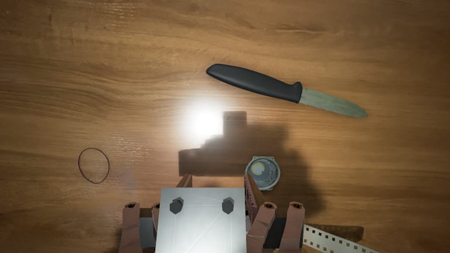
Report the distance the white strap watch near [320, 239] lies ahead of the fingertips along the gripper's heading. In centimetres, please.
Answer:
About 2.2 centimetres
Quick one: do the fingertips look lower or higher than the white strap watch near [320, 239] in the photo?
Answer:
Higher
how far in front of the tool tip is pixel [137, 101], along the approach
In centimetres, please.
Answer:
About 3.6 centimetres
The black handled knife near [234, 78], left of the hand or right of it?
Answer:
Right
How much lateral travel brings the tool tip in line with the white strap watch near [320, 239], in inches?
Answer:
Right by 5.1 inches
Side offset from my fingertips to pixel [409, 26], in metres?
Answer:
Right by 0.221 metres
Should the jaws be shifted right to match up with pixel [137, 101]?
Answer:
No
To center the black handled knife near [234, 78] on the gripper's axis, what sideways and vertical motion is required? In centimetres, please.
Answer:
Right by 1.7 centimetres, then up by 11.1 centimetres
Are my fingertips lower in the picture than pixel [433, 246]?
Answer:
No
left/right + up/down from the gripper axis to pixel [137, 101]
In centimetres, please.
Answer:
Left by 9.9 centimetres, then up by 8.5 centimetres
